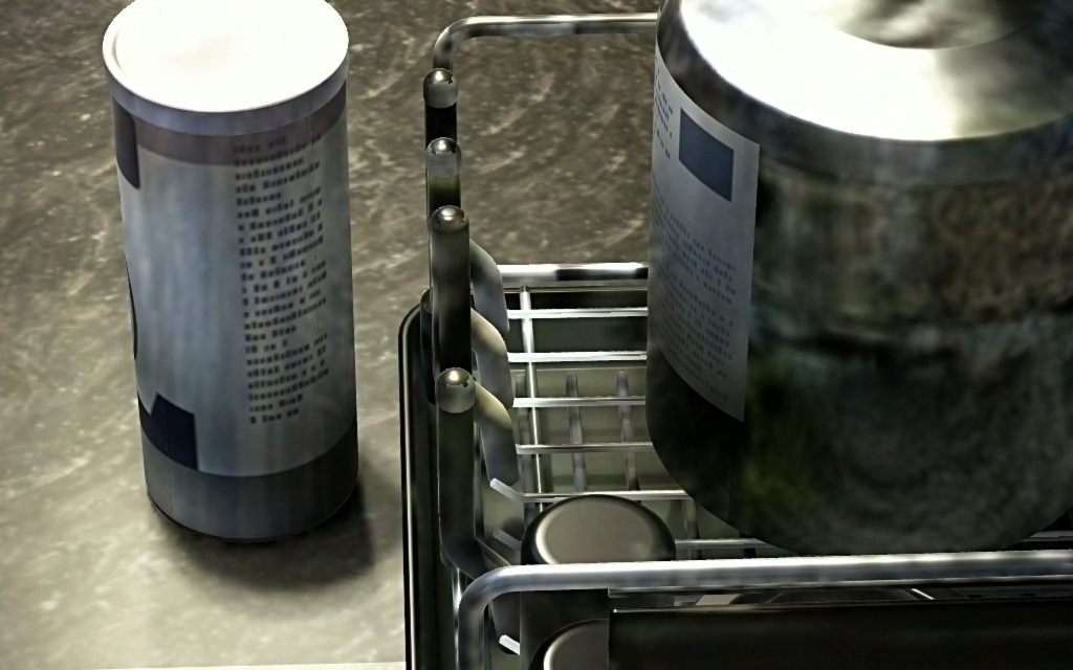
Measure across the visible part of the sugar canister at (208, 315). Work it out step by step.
Physical size ≈ 7.3 cm
Endpoints: (130, 320), (353, 308)
Size in the image = √((353 - 130)² + (320 - 308)²) = 223 px
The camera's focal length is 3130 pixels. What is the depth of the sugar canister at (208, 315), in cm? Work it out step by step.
Distance from the camera = focal length × physical size / size in the image = 3130 × 7.3 / 223 = 102.5 cm
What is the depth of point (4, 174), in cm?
123.6
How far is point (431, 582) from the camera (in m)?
1.029
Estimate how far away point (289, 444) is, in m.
1.045
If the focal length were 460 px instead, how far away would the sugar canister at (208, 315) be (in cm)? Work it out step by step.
Distance from the camera = focal length × physical size / size in the image = 460 × 7.3 / 223 = 15.1 cm
